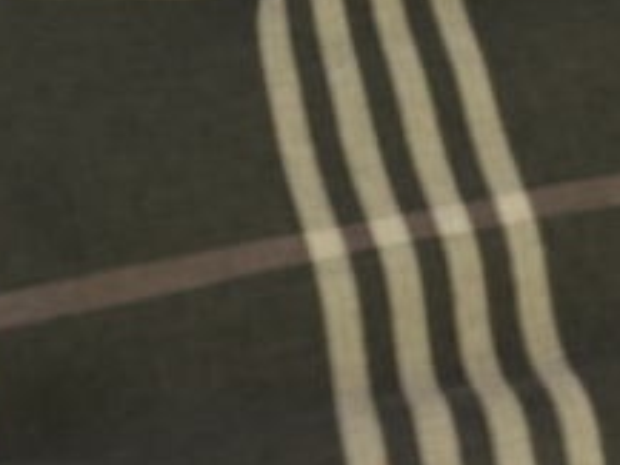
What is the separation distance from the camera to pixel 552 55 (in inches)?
14.01

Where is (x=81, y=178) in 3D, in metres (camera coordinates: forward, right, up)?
(0.336, -0.040, 0.010)

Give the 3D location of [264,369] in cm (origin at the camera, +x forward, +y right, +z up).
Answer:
(32.4, -0.8, -2.3)

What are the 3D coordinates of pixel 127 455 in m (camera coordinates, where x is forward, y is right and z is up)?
(0.318, -0.030, -0.037)

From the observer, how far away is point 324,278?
0.328m

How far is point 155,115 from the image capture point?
1.142 feet

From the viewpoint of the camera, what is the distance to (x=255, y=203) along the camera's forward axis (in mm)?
336

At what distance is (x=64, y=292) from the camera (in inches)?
13.07

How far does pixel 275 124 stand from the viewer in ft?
1.143

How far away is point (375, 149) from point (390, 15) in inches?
1.27

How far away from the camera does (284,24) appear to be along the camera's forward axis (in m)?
0.363

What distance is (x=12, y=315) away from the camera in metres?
0.332

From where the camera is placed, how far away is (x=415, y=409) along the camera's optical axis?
307 mm
